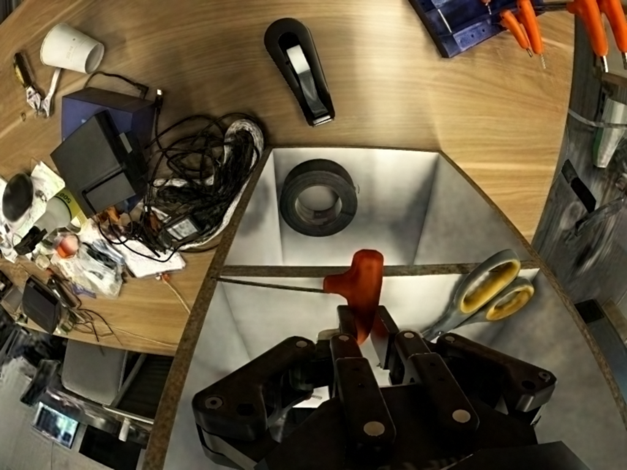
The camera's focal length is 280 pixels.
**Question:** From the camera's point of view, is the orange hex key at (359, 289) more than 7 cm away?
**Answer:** Yep.

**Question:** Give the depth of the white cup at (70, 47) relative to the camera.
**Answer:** 27.3 cm.

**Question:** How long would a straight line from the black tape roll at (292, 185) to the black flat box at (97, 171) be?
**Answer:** 33.2 cm.

